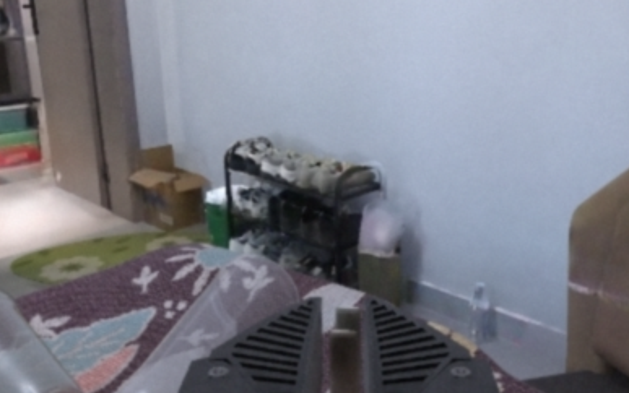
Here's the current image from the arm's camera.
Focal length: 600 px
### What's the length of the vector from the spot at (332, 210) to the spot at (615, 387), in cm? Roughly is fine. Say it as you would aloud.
one hundred thirty-three centimetres

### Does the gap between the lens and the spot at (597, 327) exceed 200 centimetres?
nope

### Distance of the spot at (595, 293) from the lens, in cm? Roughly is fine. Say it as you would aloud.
ninety-seven centimetres

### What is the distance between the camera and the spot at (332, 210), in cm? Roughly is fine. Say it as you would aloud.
two hundred eighteen centimetres

